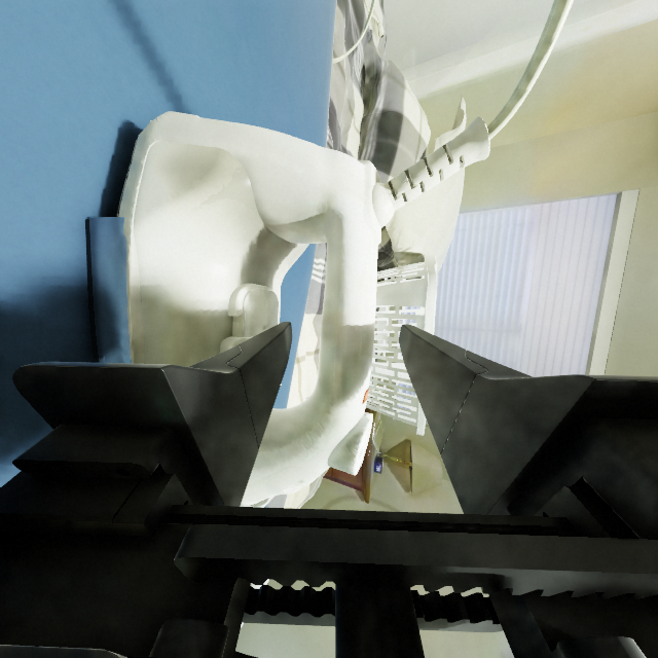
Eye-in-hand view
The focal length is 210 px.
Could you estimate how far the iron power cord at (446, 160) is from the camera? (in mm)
around 85 mm

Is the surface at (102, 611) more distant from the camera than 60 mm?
no

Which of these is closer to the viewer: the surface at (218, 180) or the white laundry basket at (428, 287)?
the surface at (218, 180)

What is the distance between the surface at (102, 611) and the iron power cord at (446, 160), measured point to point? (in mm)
around 143 mm

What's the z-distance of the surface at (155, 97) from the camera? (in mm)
around 118 mm

